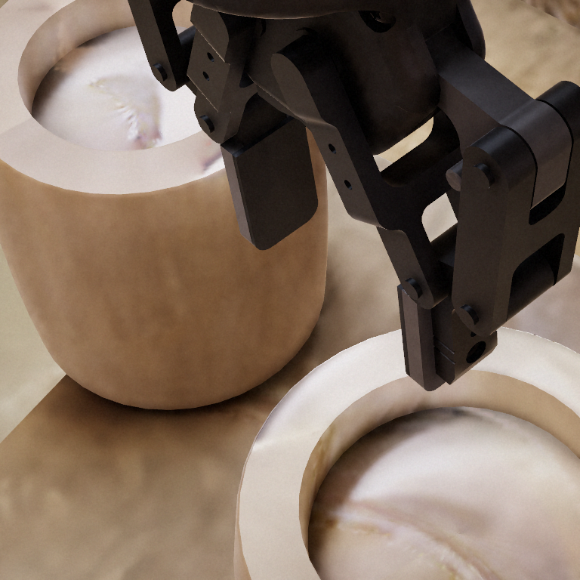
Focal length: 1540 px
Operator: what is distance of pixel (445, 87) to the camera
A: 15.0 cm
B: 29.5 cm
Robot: B
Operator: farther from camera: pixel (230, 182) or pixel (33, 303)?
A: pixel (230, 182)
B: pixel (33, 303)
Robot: B
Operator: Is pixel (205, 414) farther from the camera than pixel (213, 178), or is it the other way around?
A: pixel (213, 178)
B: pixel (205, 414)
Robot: B
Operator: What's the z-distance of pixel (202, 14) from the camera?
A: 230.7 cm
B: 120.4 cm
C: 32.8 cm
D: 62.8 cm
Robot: C
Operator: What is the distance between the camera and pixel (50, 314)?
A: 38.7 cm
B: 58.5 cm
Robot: B
